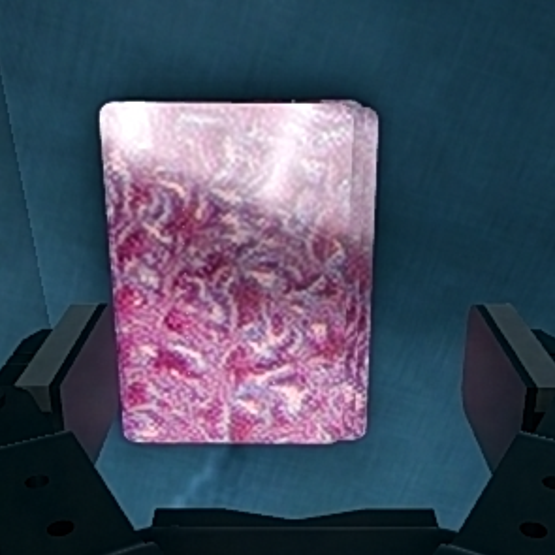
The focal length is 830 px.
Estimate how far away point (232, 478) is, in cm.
22.7
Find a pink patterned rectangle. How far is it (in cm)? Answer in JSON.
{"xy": [249, 348], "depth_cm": 20.5}
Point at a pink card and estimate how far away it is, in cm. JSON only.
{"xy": [356, 219], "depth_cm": 19.5}
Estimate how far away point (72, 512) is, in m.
0.08
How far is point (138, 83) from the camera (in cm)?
18.7
